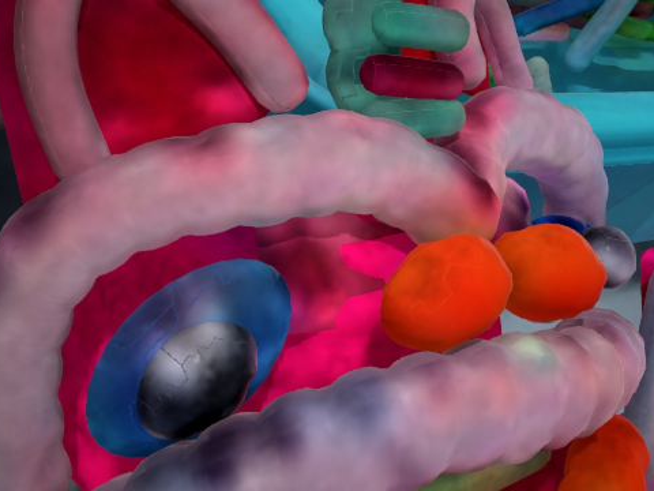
Distance of the surface at (567, 77) relative to the surface at (577, 224)?
Looks like 17.3 centimetres.

What is the distance between the camera and the surface at (534, 27)?
It's 24.2 centimetres away.

Could you estimate how far the surface at (135, 167) is from the camera?
Somewhere near 8.8 centimetres.

Estimate depth: the surface at (235, 213).
That's 9.0 centimetres.

